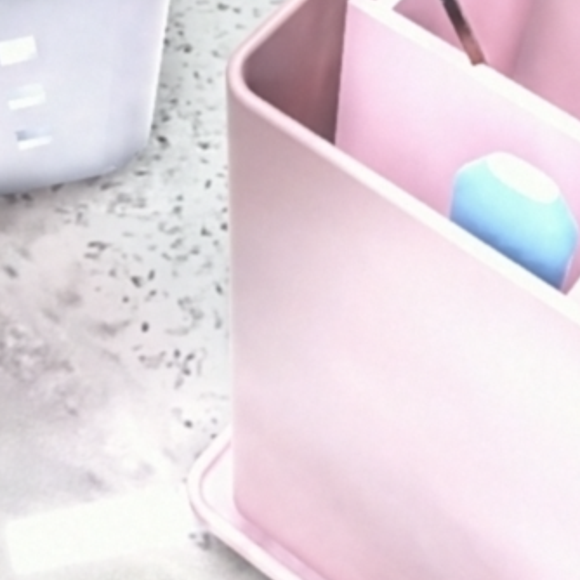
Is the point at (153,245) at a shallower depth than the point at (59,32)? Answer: No
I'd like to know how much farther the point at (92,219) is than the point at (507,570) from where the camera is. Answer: Around 13.8 cm
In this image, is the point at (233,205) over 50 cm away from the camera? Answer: No
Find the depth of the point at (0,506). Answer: Around 35.8 cm
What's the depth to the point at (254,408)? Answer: Around 29.2 cm
